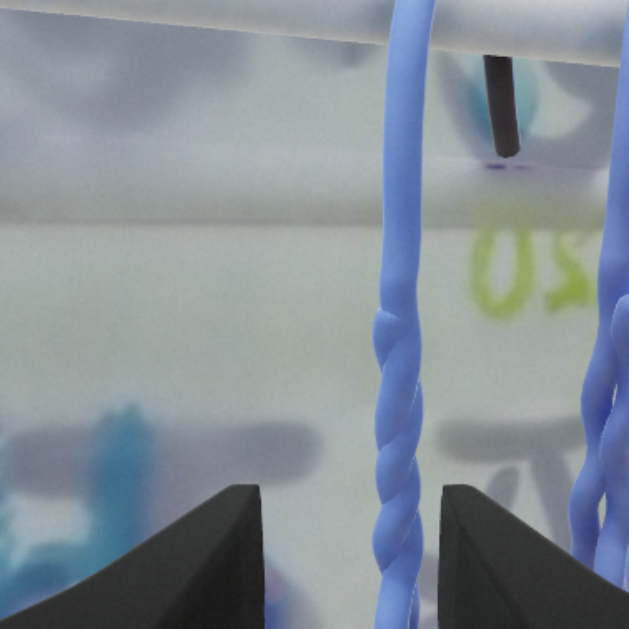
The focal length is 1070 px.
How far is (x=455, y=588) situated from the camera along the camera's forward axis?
81mm

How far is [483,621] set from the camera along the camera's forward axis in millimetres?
68

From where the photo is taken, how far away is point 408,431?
0.394 feet

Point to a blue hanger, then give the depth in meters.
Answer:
(403, 112), 0.108 meters

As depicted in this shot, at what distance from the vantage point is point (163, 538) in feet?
0.246

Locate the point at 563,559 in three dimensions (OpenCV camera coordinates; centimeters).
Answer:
(1.6, 1.6, 6.8)

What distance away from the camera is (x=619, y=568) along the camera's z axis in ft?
0.456

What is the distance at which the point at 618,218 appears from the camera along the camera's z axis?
0.125 metres

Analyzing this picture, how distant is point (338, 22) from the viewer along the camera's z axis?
11.6 cm

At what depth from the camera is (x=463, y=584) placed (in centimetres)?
7.6

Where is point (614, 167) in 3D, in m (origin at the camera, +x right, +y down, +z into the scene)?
(0.035, -0.017, 0.123)
